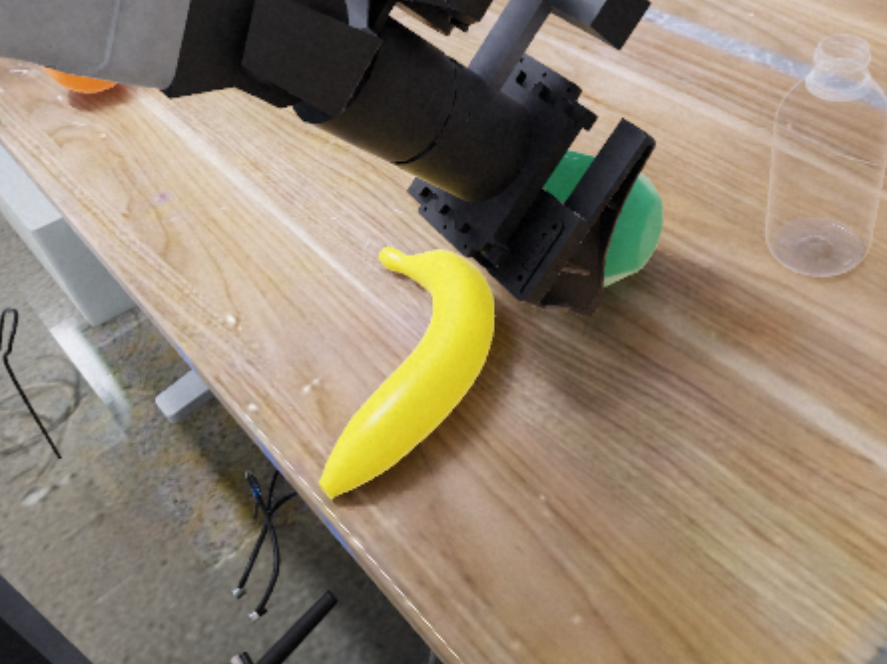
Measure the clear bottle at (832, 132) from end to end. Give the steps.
Physical size ≈ 13.7 cm
Endpoints: (808, 274), (849, 34)
Apparent size = √((849 − 808)² + (274 − 34)²) = 243 px
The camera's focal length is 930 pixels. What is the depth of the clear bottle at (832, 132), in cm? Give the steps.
Depth = focal length × physical size ÷ apparent size = 930 × 13.7 ÷ 243 = 52.4 cm
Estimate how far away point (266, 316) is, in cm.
58.6
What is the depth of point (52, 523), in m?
1.558
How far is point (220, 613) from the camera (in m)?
1.397
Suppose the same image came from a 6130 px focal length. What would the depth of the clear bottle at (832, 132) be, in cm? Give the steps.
Depth = focal length × physical size ÷ apparent size = 6130 × 13.7 ÷ 243 = 345.6 cm
